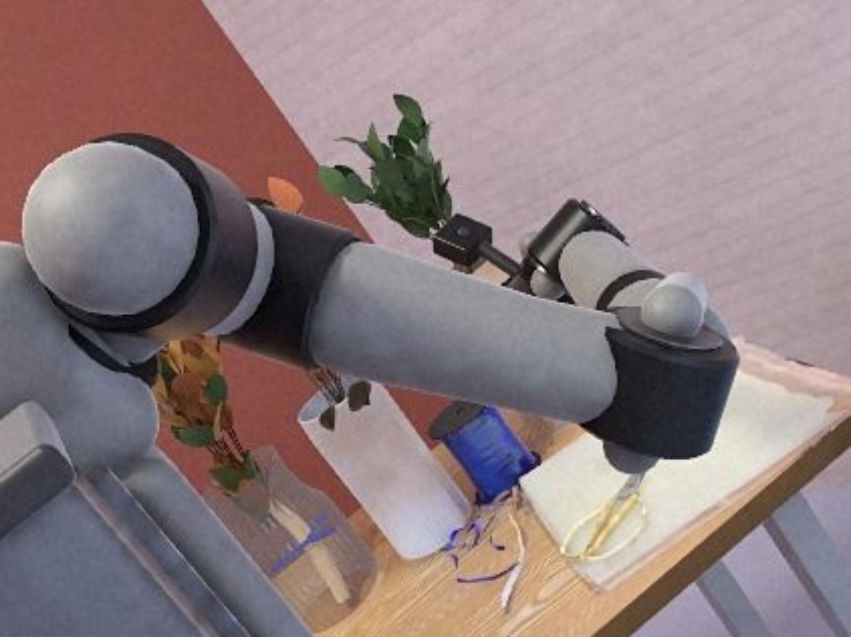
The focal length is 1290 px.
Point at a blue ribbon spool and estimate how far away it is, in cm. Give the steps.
Location: (478, 454)
Edge pixels: (461, 467), (507, 423)
Size in pixels = √((507 − 461)² + (467 − 423)²) = 64 px
Physical size ≈ 7.0 cm
Depth = focal length × physical size ÷ size in pixels = 1290 × 7.0 ÷ 64 = 141.1 cm
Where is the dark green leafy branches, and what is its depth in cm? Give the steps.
Location: (414, 198)
Edge pixels: (377, 207), (423, 115)
Size in pixels = √((423 − 377)² + (207 − 115)²) = 103 px
Physical size ≈ 12.0 cm
Depth = focal length × physical size ÷ size in pixels = 1290 × 12.0 ÷ 103 = 150.3 cm
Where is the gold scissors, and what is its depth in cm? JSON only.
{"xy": [599, 535], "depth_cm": 121.3}
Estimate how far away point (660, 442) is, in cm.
72.2
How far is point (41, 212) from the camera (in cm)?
56.6
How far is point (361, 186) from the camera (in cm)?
141.9
